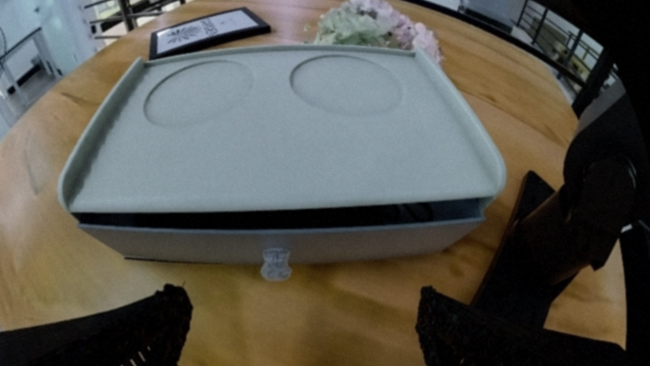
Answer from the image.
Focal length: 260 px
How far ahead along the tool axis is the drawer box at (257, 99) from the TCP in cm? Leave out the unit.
8.0
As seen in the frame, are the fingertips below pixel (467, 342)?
no
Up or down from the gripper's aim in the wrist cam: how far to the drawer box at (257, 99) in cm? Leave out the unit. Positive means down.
-7.7
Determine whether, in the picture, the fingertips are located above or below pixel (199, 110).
below
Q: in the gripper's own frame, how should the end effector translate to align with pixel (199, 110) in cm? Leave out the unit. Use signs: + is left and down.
(6.4, -7.3)
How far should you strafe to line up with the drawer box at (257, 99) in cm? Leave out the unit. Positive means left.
2.8
